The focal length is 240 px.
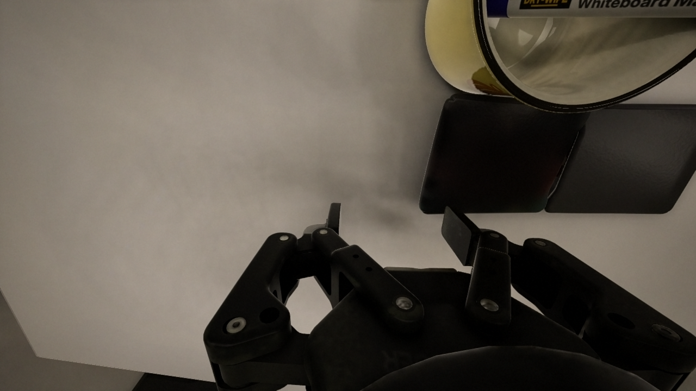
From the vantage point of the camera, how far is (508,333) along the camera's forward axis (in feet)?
0.236

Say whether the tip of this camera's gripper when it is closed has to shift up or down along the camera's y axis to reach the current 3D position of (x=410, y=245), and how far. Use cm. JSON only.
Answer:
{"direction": "down", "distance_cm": 3.6}

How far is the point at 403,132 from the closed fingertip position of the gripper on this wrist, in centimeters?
6.5

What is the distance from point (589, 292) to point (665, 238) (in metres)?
0.247

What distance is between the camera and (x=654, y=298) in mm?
257

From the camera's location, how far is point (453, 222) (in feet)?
0.496

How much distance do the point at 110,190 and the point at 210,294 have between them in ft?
0.456

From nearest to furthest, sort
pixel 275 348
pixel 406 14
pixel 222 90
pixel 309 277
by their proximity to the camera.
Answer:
1. pixel 275 348
2. pixel 406 14
3. pixel 222 90
4. pixel 309 277

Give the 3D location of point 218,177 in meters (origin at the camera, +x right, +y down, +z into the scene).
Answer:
(-0.111, -0.016, 0.211)

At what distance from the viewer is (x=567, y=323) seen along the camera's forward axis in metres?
0.097

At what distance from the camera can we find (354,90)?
0.179 metres

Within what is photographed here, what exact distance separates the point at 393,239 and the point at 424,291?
147mm

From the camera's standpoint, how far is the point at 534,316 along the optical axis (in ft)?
0.255

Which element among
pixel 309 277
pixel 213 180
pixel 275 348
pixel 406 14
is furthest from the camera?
pixel 309 277

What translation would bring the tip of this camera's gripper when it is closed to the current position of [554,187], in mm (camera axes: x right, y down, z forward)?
(145, -19, 34)

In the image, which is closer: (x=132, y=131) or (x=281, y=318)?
(x=281, y=318)

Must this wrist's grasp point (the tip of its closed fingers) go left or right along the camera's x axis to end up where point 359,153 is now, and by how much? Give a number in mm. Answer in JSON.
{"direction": "left", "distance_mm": 21}

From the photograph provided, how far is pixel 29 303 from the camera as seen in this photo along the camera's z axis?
284mm

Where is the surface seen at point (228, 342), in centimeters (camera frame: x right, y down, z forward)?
(-3.2, 4.0, 6.6)

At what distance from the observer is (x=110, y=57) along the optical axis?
6.84 inches

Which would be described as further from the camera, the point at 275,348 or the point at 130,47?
the point at 130,47

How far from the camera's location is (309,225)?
22.9 cm

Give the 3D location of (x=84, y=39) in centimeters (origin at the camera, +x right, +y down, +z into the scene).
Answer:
(-18.3, -10.8, 17.0)

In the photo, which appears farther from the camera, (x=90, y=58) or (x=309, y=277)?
(x=309, y=277)

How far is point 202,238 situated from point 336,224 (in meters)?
0.174

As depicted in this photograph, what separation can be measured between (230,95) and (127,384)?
28.60 inches
